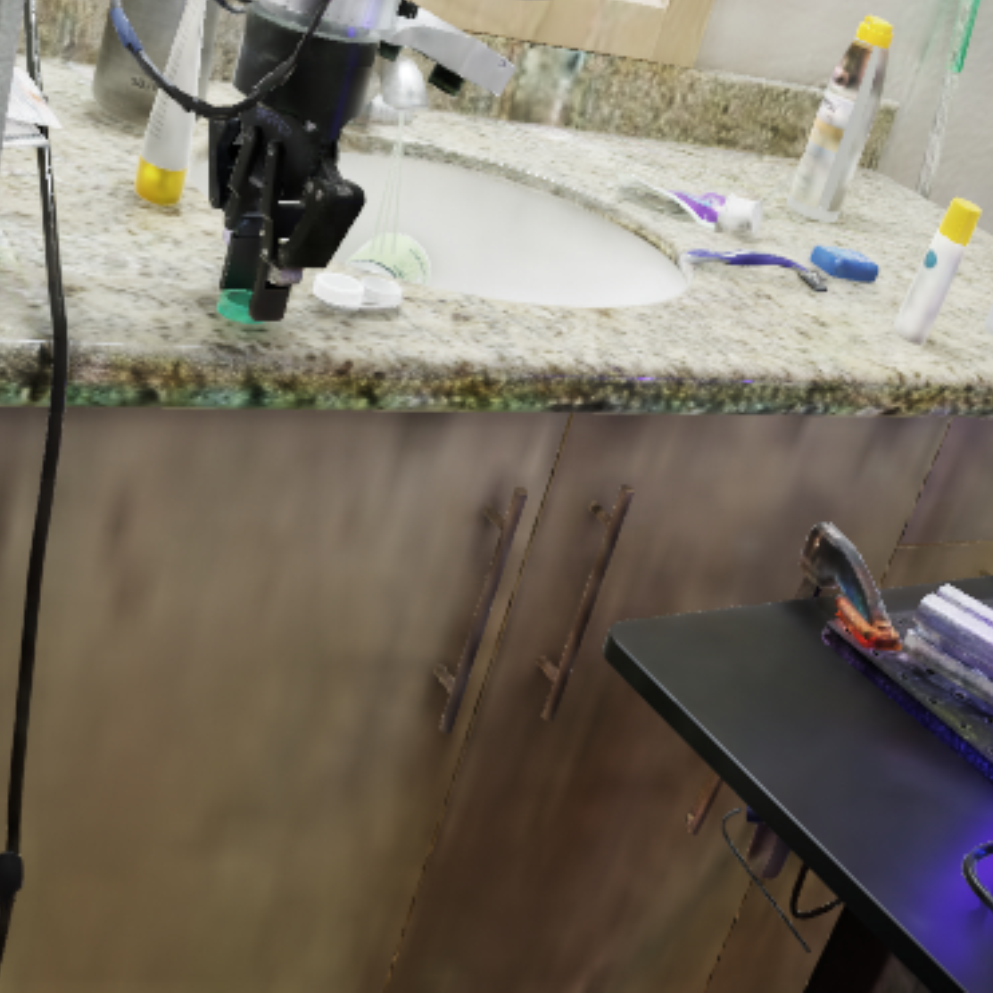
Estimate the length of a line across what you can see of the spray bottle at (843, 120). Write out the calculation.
Real size ~ 16.9 cm
Edges: (810, 216), (870, 45)
Apparent size = sqrt((870 - 810)**2 + (216 - 45)**2) = 181 px
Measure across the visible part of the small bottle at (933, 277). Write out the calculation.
Real size ~ 8.5 cm
Edges: (907, 339), (950, 240)
Apparent size = sqrt((950 - 907)**2 + (339 - 240)**2) = 108 px
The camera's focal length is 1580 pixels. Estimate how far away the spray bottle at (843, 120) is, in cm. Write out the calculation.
Depth = focal length * real size / apparent size = 1580 * 16.9 / 181 = 147.5 cm
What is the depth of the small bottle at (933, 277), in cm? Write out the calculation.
Depth = focal length * real size / apparent size = 1580 * 8.5 / 108 = 124.4 cm
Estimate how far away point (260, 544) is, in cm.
100.3
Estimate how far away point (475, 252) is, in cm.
146.2
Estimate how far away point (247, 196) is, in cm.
91.3
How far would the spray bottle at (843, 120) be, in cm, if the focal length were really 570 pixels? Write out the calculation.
Depth = focal length * real size / apparent size = 570 * 16.9 / 181 = 53.2 cm
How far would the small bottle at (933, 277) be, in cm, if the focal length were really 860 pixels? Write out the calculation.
Depth = focal length * real size / apparent size = 860 * 8.5 / 108 = 67.7 cm
